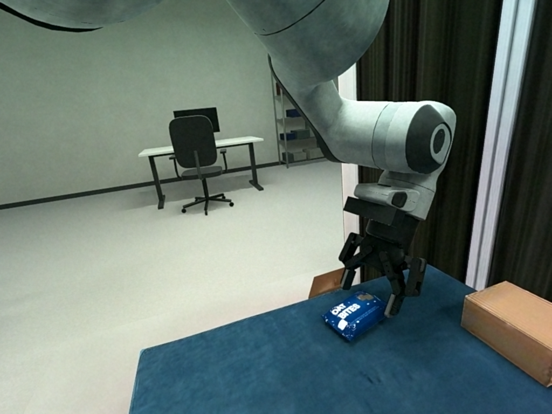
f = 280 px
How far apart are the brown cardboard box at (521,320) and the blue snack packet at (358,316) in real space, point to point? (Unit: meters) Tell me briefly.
About 0.210 m.

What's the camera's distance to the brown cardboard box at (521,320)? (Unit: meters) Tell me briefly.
Somewhere near 0.367 m.

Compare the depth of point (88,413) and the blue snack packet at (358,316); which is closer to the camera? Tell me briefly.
The blue snack packet at (358,316), I think.

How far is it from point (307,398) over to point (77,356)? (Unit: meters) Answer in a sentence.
They're about 1.564 m apart.

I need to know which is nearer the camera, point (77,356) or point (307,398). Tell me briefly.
Looks like point (307,398).

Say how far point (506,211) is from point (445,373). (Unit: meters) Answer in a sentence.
I'd say 0.598 m.

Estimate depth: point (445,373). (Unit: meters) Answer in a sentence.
The depth is 0.367 m.

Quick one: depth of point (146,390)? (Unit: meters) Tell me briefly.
Somewhere near 0.387 m.

